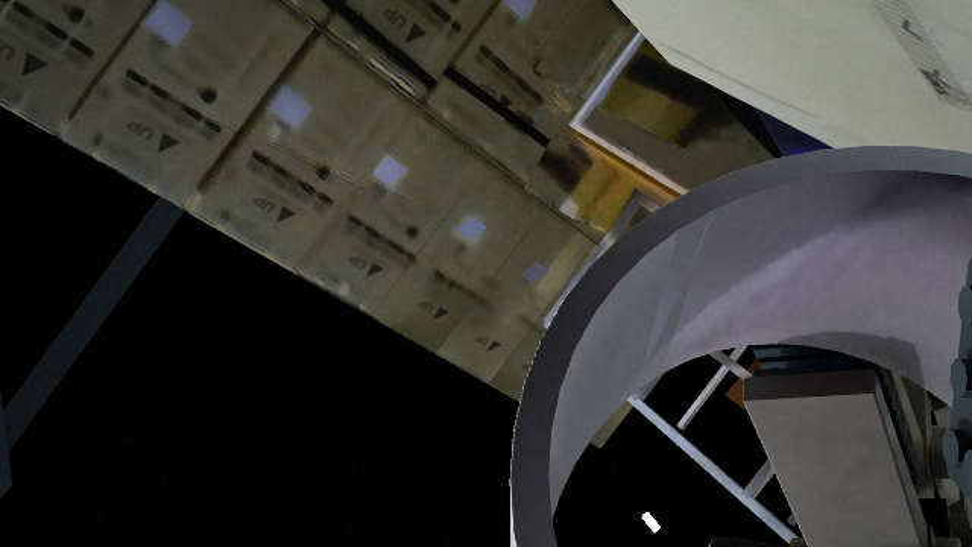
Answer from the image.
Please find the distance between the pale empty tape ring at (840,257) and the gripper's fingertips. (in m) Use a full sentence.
Measured at the fingertips, my distance to the pale empty tape ring at (840,257) is 0.071 m.
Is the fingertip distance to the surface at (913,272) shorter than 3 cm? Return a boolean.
False
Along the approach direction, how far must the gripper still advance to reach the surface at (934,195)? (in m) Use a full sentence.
Only counting the approach direction, the surface at (934,195) is forward of the fingertip plane by 0.036 m.
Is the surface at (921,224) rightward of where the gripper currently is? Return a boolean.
True
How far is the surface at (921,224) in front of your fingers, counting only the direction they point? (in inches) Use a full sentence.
Depth-wise, along the approach, the surface at (921,224) lies in front of the fingers by 1.6 in.
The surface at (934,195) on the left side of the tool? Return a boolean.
False
